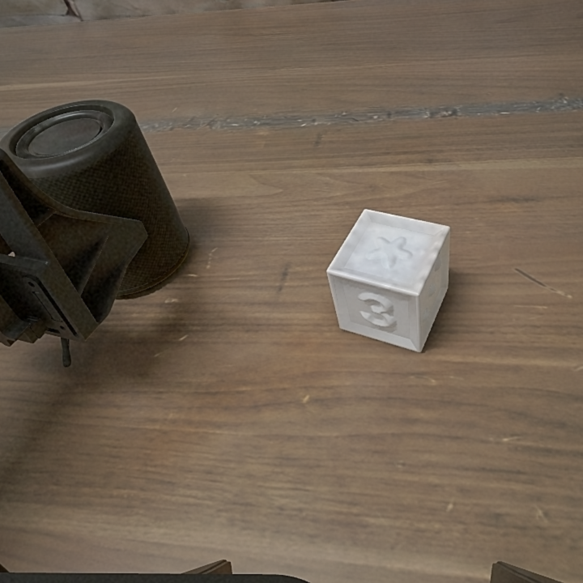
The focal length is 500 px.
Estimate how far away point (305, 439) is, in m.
0.262
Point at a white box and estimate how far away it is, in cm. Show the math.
Pixel: (374, 303)
Opposite edges: (369, 337), (405, 217)
Size in pixels = √((405 − 369)² + (337 − 217)²) = 125 px
Physical size ≈ 7.3 cm
Depth = focal length × physical size ÷ size in pixels = 500 × 7.3 ÷ 125 = 29.2 cm
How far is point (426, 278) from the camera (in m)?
0.254
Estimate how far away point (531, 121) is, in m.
0.421
